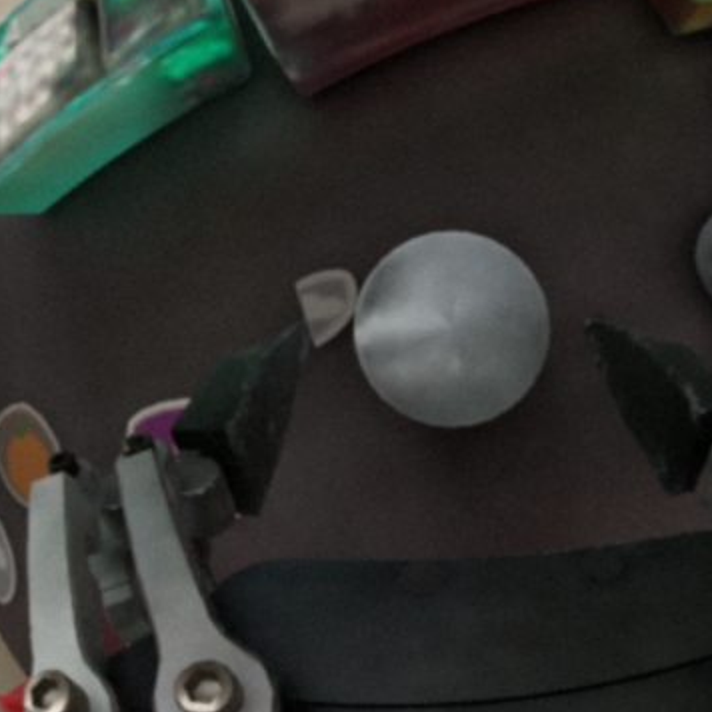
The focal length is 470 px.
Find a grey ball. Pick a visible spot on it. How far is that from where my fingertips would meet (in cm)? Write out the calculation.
Where the fingertips would meet: at (449, 320), depth ≈ 13.4 cm
Grey ball: at (445, 299), depth ≈ 11.0 cm
Ahead = object depth − fingertip depth = 11.0 − 13.4 = -2.4 cm
Right of the fingertips ≈ -0.3 cm
Down from the fingertips ≈ -0.3 cm
Total distance = √(ahead² + right² + down²) = √((-2.4)² + (-0.3)² + (-0.3)²) = 2.4 cm
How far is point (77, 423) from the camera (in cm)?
18.4
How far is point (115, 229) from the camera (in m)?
0.175
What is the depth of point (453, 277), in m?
0.111
